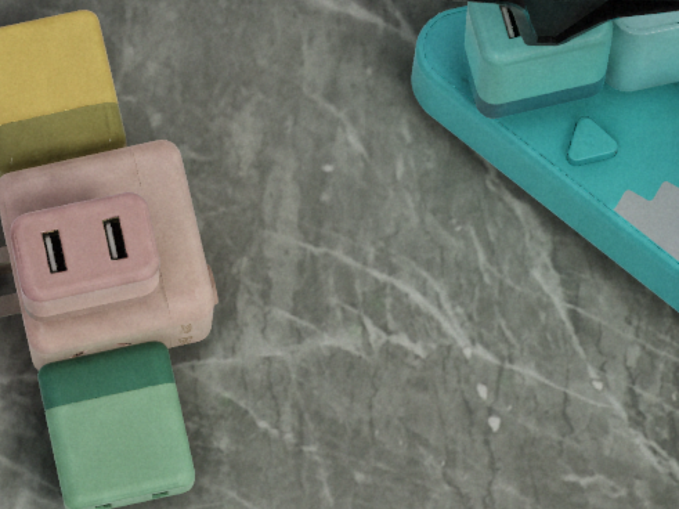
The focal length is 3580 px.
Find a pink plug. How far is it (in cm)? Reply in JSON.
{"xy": [82, 252], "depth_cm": 103.8}
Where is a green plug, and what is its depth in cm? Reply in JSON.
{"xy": [118, 464], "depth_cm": 109.7}
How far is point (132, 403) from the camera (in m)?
1.100
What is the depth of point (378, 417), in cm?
113.7
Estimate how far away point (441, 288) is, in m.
1.146
